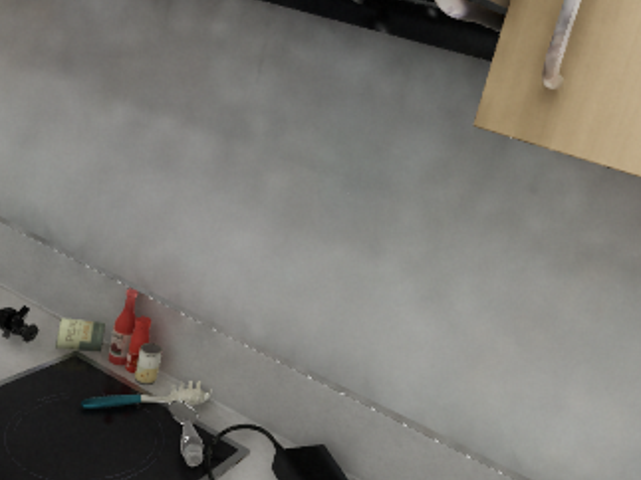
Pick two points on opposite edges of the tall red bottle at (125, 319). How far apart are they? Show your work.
Actual size ≈ 11.1 cm
Edge pixels: (115, 364), (132, 289)
Apparent size = √((132 - 115)² + (364 - 289)²) = 77 px
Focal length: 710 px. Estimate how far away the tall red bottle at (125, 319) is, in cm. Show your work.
Distance from the camera = focal length · actual size / apparent size = 710 · 11.1 / 77 = 102.4 cm
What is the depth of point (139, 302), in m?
0.996
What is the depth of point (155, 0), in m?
0.941
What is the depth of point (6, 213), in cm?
112.0
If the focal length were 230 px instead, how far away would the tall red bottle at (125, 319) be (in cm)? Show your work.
Distance from the camera = focal length · actual size / apparent size = 230 · 11.1 / 77 = 33.2 cm
